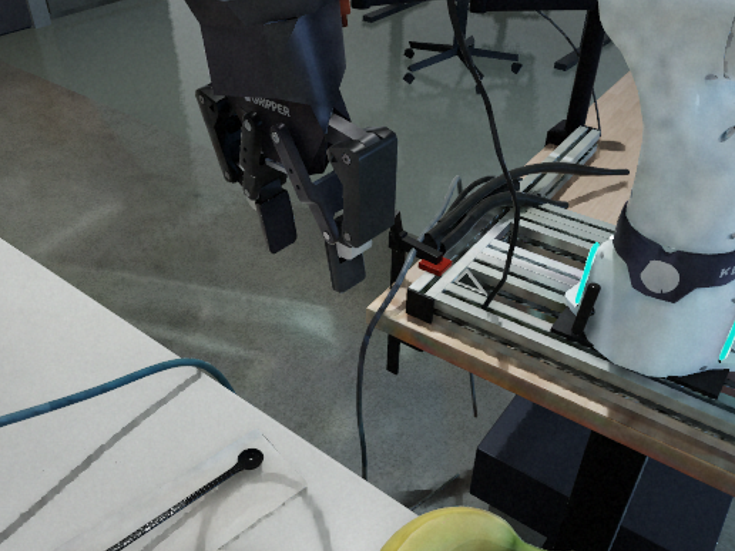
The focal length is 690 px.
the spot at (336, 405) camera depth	1.81 metres
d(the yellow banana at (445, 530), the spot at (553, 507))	0.87 metres
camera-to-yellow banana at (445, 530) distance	0.52 metres
